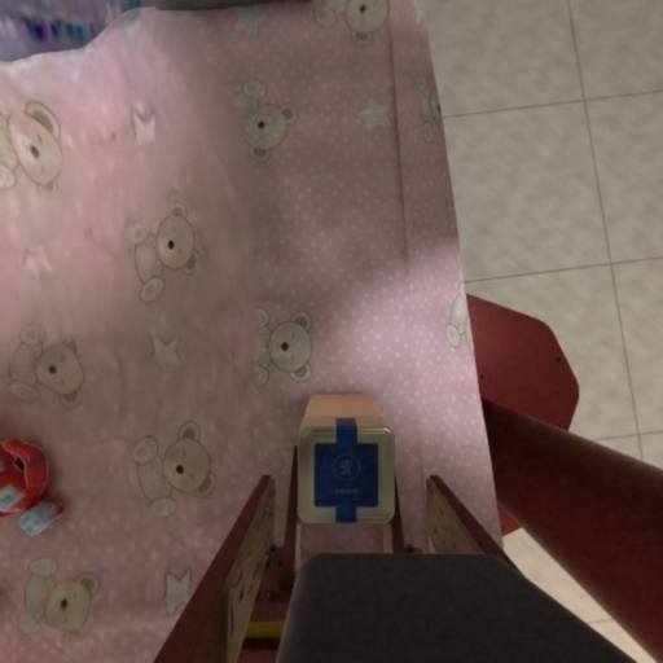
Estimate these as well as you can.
Could you work out the distance between the square tin at pixel (316, 403) and the spot at pixel (521, 544)? around 1105 mm
In this photo, does the square tin at pixel (316, 403) lie less than 200 mm from the point the shot was taken from? Write 1 for yes and 0 for no. 1
Compute the depth of the spot at pixel (605, 31) in camera coordinates. around 748 mm
Which is the more distant of the spot at pixel (618, 635) and the spot at pixel (372, 223)? the spot at pixel (618, 635)
Estimate, in the real 3D scene, the distance from the spot at pixel (372, 223) to the spot at pixel (605, 31). around 1508 mm
Measure the spot at pixel (58, 99) to the spot at pixel (203, 456), straight line. around 286 mm
Nearer to camera: the spot at pixel (521, 544), or the spot at pixel (203, 456)? the spot at pixel (203, 456)
